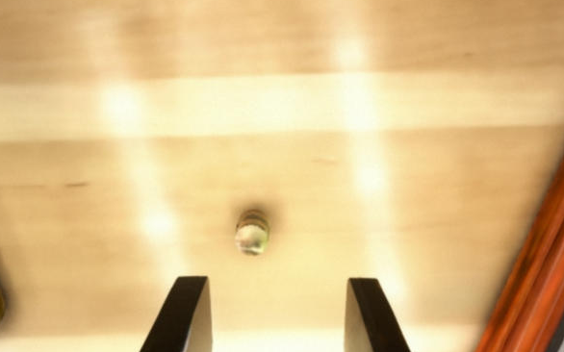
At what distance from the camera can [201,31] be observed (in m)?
0.178

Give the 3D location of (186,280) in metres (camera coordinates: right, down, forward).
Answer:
(-0.021, 0.023, 0.089)

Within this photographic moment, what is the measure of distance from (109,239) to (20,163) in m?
0.055

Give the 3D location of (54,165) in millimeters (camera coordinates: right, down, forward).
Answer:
(-108, -5, 192)

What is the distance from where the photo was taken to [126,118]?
18.7 cm

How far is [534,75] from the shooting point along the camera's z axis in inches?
7.19

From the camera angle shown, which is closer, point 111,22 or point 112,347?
point 111,22

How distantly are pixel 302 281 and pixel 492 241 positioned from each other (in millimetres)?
96

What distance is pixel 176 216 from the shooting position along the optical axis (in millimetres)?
198

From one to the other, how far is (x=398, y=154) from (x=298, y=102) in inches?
2.09

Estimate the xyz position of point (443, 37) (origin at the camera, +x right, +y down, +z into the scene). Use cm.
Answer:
(7.1, -6.1, 17.9)

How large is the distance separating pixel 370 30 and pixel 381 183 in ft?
0.229

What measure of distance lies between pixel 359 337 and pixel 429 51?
142mm

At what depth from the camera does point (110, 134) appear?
18.8cm

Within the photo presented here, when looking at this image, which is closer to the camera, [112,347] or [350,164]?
[350,164]

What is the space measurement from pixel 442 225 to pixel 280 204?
3.16 inches

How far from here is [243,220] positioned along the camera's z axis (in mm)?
186

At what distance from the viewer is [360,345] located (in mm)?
79

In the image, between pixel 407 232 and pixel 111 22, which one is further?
pixel 407 232

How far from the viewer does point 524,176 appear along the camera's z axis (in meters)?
0.193

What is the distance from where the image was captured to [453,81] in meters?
0.183
